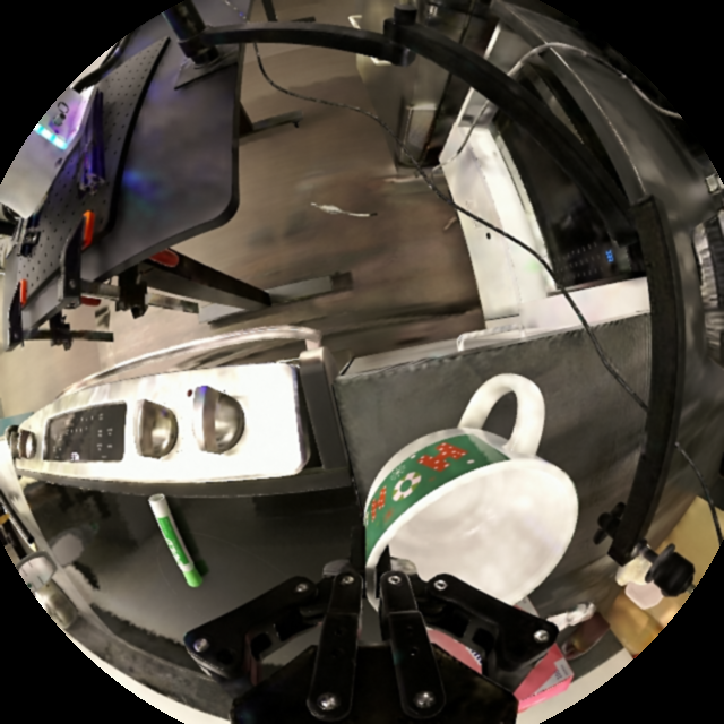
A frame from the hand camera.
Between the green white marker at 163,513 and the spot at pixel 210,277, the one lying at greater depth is the spot at pixel 210,277.
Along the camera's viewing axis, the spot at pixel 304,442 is 21.1 centimeters out.
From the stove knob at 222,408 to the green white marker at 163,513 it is 13.4 centimeters.
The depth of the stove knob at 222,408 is 20.6 centimeters.
